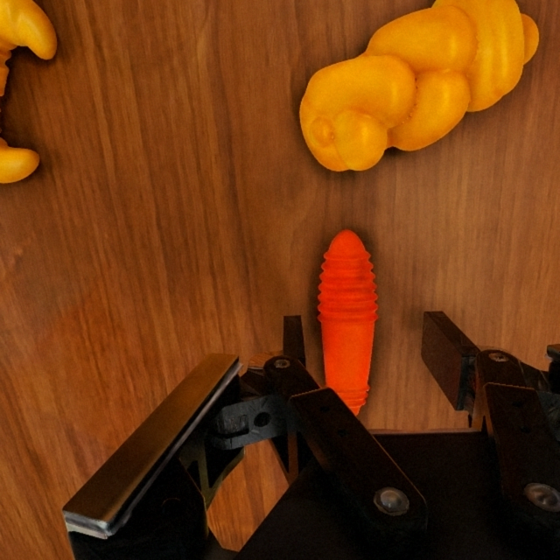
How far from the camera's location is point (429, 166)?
0.16 m

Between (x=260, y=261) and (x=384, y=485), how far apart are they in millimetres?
110

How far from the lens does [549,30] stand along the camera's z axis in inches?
5.58

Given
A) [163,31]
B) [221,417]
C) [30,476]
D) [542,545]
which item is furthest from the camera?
[30,476]

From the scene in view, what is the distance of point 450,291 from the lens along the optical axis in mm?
173

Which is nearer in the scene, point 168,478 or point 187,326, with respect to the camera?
point 168,478

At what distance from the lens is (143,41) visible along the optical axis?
5.68 inches

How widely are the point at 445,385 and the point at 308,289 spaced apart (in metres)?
0.06

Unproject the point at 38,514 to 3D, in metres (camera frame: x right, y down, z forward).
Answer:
(-0.127, 0.123, 0.214)

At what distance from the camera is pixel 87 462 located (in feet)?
0.67

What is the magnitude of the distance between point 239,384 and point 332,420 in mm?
34

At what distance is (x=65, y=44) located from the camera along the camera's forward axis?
0.14 metres

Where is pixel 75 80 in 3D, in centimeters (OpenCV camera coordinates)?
(-7.4, -7.3, 14.8)

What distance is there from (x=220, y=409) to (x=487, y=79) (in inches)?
4.99

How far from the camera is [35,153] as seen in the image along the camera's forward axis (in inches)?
5.95

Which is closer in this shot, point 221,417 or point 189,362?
point 221,417

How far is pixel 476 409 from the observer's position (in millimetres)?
112

